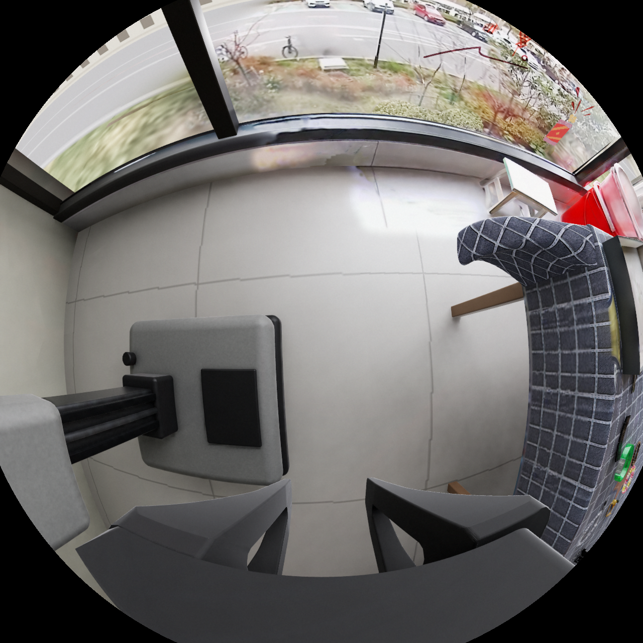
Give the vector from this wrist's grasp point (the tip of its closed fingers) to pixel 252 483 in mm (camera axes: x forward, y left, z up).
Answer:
(441, 186, -357)

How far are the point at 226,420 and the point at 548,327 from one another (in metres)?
0.736

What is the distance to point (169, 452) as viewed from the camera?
0.529 metres

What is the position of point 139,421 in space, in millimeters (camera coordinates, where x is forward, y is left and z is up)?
(402, 405, -222)

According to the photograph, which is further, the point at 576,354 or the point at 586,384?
the point at 576,354

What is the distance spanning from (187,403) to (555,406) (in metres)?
0.831

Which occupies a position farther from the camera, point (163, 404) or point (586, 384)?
point (163, 404)

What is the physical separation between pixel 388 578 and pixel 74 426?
48.3 cm

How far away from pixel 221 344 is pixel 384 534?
57.2 centimetres

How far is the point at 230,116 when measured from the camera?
0.534m

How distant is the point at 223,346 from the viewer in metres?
0.566

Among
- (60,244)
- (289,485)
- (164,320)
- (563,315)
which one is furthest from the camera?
(60,244)

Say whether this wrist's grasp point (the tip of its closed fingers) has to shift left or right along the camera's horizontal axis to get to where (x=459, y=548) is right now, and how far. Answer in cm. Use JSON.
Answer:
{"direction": "right", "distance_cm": 1.9}

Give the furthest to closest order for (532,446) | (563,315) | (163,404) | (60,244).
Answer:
(60,244) > (163,404) > (532,446) > (563,315)

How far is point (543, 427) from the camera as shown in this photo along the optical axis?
0.979ft

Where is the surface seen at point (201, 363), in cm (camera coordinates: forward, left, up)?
(56.1, 30.6, -10.8)

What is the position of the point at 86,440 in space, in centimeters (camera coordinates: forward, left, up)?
(23.9, 40.5, -20.4)

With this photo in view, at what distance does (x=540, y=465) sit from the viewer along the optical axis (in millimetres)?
279

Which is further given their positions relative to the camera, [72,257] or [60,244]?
[72,257]

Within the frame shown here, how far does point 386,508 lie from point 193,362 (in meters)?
0.613

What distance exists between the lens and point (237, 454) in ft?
1.752

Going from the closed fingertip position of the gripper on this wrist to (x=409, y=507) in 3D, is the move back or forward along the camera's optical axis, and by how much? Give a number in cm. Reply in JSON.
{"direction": "back", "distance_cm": 4.4}

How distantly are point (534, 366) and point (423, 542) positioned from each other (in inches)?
20.31

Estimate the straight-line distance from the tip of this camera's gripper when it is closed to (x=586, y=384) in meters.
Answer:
0.445

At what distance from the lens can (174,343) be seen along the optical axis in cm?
56.6

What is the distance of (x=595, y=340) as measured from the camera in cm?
20.3

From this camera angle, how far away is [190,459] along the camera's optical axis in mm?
529
